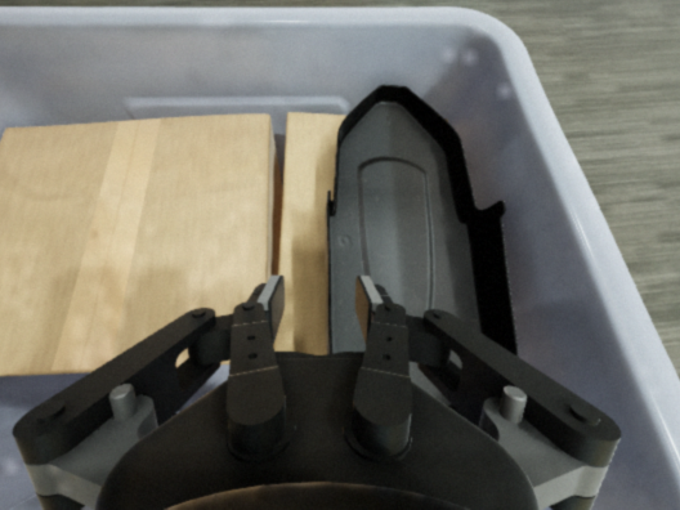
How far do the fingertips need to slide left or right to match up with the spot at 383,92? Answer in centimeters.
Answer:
7.0 cm to the right
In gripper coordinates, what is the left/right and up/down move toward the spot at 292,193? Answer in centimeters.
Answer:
2.8 cm to the left, then 4.8 cm up
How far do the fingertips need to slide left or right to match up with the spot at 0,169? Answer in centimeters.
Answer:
33.5 cm to the left
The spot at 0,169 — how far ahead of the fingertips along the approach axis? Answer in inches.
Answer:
6.1 in
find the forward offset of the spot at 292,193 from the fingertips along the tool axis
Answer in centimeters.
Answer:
13.8 cm
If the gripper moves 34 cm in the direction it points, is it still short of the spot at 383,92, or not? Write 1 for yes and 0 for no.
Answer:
0
